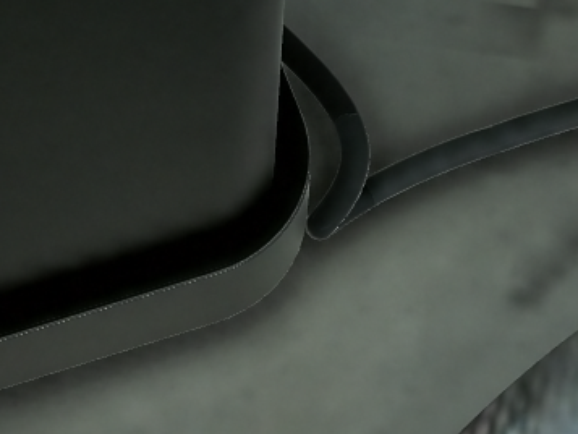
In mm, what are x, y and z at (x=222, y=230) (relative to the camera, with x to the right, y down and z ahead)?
(-14, 3, 518)

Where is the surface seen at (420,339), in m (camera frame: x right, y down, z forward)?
(0.030, 0.028, 0.553)

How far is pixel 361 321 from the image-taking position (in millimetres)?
554

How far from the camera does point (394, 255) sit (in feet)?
1.845

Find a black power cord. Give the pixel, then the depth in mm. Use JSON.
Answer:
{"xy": [357, 199], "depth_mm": 558}

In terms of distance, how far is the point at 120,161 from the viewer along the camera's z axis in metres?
0.473

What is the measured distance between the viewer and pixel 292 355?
0.550 meters

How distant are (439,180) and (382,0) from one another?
52 millimetres

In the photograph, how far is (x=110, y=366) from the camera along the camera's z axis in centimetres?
54.7

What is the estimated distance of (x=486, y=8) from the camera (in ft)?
1.948

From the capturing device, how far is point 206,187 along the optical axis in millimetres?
496

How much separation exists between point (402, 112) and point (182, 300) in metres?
0.086

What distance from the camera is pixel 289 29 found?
56.8cm
